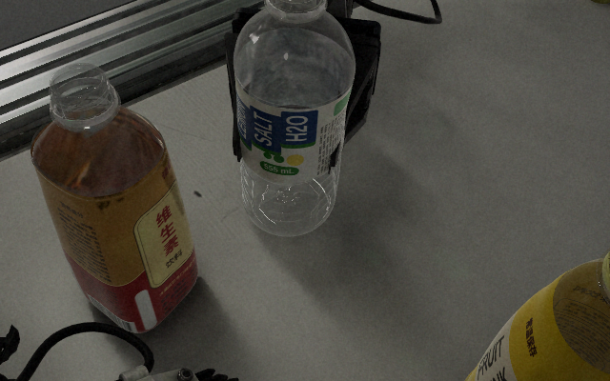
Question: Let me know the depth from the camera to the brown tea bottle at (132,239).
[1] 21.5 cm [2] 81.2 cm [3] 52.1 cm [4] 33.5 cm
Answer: 4

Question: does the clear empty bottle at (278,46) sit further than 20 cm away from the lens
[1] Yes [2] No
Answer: 1

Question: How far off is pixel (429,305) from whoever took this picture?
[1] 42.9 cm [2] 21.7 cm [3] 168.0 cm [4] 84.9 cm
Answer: 1

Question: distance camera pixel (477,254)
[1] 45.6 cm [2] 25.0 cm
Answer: 1

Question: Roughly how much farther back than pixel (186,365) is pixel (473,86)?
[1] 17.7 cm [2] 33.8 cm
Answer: 1

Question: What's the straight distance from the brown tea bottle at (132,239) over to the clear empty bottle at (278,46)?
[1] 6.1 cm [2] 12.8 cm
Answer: 2

